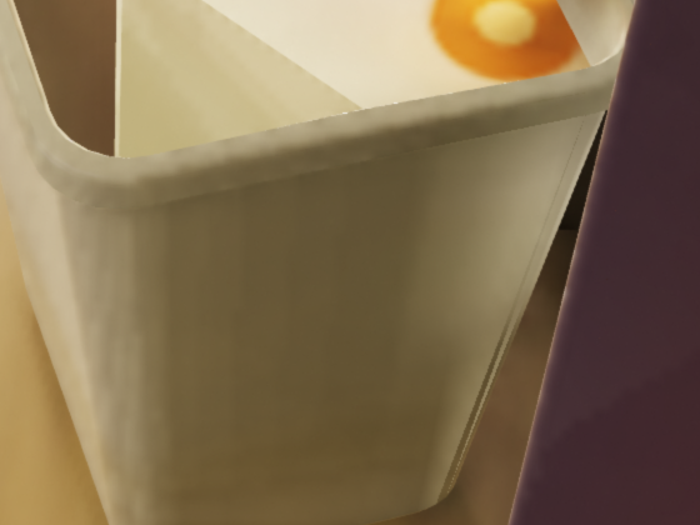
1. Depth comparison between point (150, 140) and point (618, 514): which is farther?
Point (150, 140)
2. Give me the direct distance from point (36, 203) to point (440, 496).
21.4 centimetres
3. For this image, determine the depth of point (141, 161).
54.2 centimetres
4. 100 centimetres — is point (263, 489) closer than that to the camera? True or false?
True
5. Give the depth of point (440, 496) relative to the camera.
79.4 centimetres
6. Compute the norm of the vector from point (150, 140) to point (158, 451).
10.4 centimetres
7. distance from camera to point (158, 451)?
68.8 centimetres
